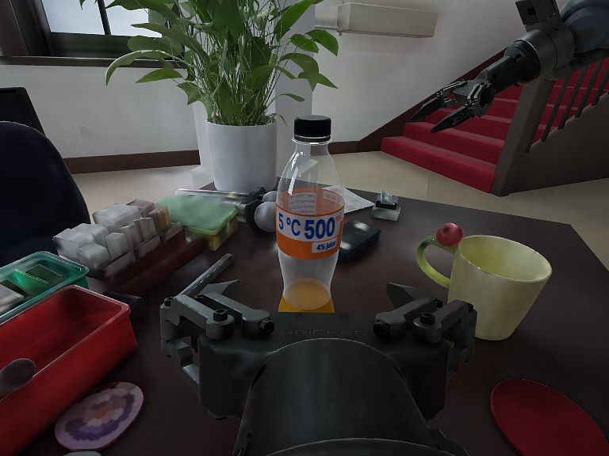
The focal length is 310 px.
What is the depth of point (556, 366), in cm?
33.5
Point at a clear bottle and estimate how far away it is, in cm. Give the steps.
Location: (313, 214)
Edges: (276, 222), (343, 224)
Size in pixels = √((343 − 276)² + (224 − 222)²) = 67 px
Physical size ≈ 6.2 cm
Distance = focal length × physical size / size in pixels = 310 × 6.2 / 67 = 28.7 cm
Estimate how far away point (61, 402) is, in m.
0.27
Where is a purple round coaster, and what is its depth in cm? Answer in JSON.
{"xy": [80, 425], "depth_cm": 26.7}
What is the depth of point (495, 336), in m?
0.36
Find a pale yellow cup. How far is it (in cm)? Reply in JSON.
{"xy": [498, 304], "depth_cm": 33.1}
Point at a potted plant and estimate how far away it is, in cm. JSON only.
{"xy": [251, 161], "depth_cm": 68.0}
